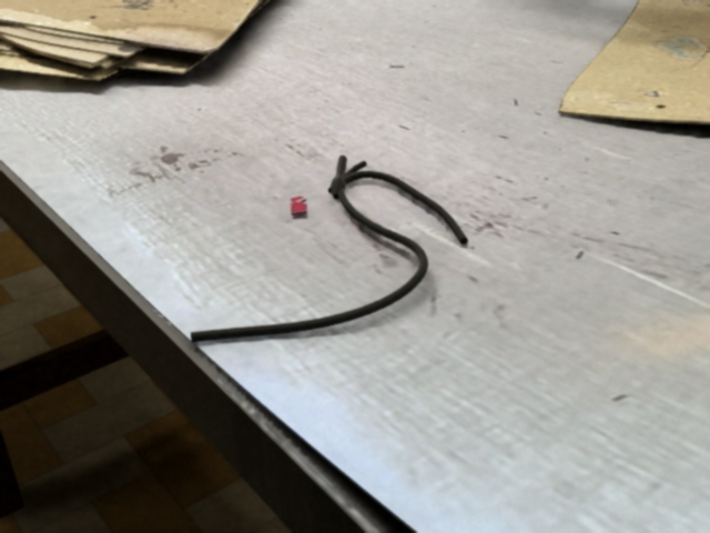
From where this photo was taken, how far away is the black looped cord at <338, 181> (cm)? Just the number.
39.3
From where the camera stands, is the point at <59, 53> or the point at <265, 207> closer?
point at <265, 207>
depth from camera for the point at <383, 405>
(in cm) Just the number.
26.3
what depth is the point at <195, 173> at
(in cm) Just the number.
41.6
The point at <163, 150> closer than 80 centimetres to the lens? Write 1 for yes and 0 for no.
1
Compute the depth of the point at <40, 510> in camera coordinates. (in cm) Just the number.
142.2
How far away does the point at <117, 262> sit from the point where this was shot (cm)? Just the number.
34.6
